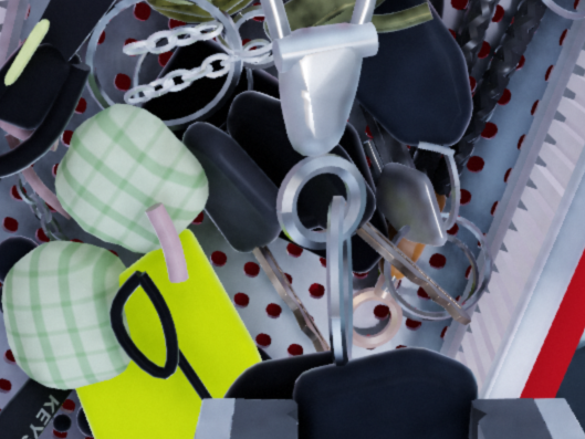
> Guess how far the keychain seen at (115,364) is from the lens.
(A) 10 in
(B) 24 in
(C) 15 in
A
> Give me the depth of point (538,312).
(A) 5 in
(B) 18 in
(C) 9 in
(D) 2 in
C
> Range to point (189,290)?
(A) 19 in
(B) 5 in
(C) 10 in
C
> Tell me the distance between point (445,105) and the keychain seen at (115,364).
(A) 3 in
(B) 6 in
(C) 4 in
C
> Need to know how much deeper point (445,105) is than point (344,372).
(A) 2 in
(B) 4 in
B
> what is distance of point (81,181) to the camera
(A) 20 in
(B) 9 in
B
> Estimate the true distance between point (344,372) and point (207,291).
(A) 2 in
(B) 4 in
B
